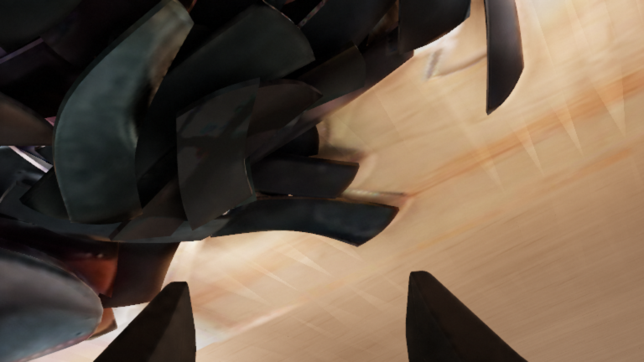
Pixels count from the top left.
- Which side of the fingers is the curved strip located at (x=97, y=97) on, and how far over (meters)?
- I'd say 0.034m left.
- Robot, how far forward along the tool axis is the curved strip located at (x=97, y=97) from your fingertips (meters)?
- I'd say 0.024m.
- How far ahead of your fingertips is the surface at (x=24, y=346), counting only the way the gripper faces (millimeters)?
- Still 71mm.
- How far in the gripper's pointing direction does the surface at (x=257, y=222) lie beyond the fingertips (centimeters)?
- 8.7cm in the pointing direction.
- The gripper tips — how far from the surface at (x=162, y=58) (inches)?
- 1.9in.
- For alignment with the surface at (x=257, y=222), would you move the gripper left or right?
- From what I can see, left.
